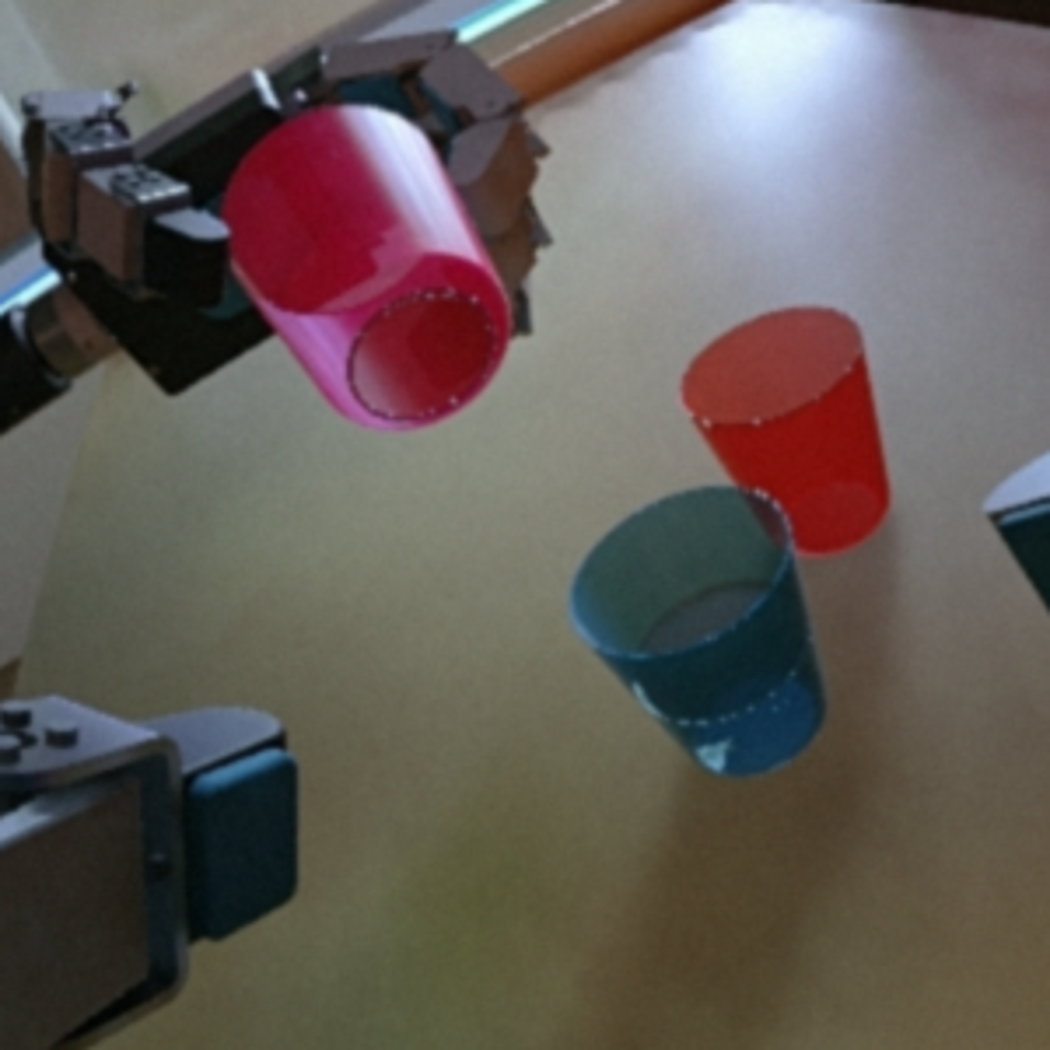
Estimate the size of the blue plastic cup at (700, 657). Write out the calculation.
Real size ≈ 10.2 cm
Endpoints: (663, 497), (728, 776)
Size in pixels = √((728 − 663)² + (776 − 497)²) = 286 px
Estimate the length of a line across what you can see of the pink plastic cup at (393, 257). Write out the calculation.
Real size ≈ 6.6 cm
Endpoints: (266, 319), (468, 221)
Size in pixels = √((468 − 266)² + (319 − 221)²) = 225 px
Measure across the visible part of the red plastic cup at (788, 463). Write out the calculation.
Real size ≈ 10.3 cm
Endpoints: (761, 315), (806, 555)
Size in pixels = √((806 − 761)² + (555 − 315)²) = 244 px
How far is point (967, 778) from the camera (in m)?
0.33
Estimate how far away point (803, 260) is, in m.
0.66
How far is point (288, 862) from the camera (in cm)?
12.8
